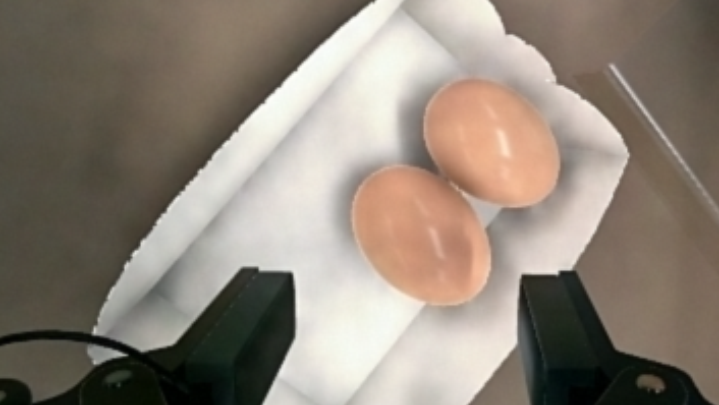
Estimate the distance between the camera and the egg at pixel column 445, row 265. Answer in a sentence.
Seen from the camera, the egg at pixel column 445, row 265 lies at a depth of 8.0 inches.
Estimate the camera's range to point column 92, row 265. Answer in a sentence.
Measured from the camera, point column 92, row 265 is 9.2 inches away.
What is the distance between the camera and point column 143, row 300? Answer in a sentence.
Point column 143, row 300 is at a depth of 9.1 inches.
Could you tell me how far apart the egg at pixel column 445, row 265 and point column 471, row 344 really are? Answer in a sentence.
The direct distance between the egg at pixel column 445, row 265 and point column 471, row 344 works out to 1.7 inches.
Estimate how far point column 200, row 51 lies from point column 166, row 233 in the physical scene. Answer in a sentence.
The direct distance between point column 166, row 233 and point column 200, row 51 works out to 2.7 inches.
So how far away from us is point column 642, row 237 in this picture? Answer in a sentence.
In this image, the depth of point column 642, row 237 is roughly 10.3 inches.
distance from camera to point column 200, row 51? Answer in a sentence.
The estimated depth of point column 200, row 51 from the camera is 8.8 inches.
Distance, point column 271, row 375 to point column 92, row 265? Answer in a sentence.
The segment joining point column 271, row 375 and point column 92, row 265 has a length of 4.6 inches.
